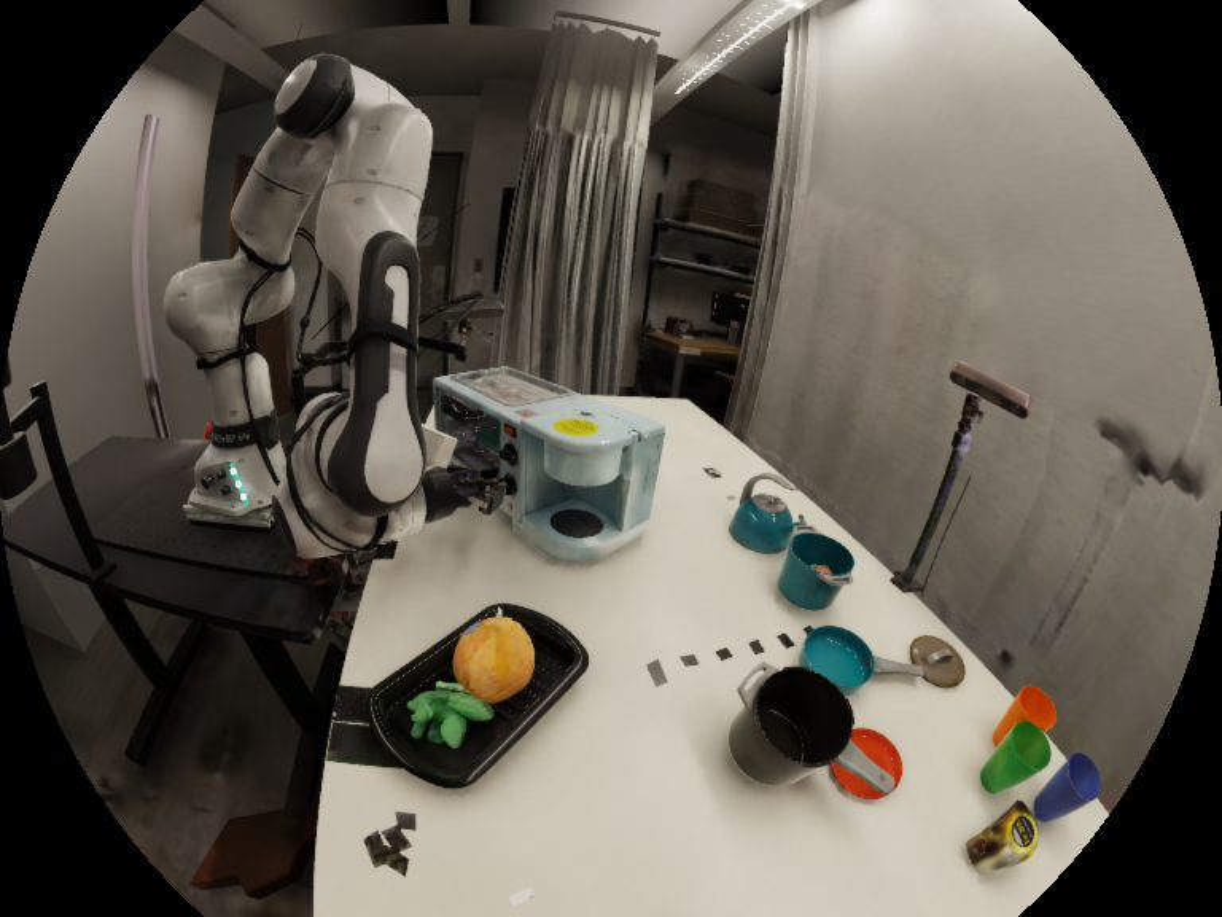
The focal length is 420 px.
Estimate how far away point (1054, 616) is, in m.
0.471
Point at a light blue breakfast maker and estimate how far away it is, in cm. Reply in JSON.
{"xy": [589, 494], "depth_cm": 72.5}
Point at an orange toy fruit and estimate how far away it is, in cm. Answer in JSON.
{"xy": [489, 659], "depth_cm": 36.9}
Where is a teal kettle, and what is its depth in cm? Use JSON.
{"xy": [756, 527], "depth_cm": 70.9}
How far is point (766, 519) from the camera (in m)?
0.706
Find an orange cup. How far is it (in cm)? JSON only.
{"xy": [1014, 710], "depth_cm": 29.1}
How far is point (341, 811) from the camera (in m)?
0.236
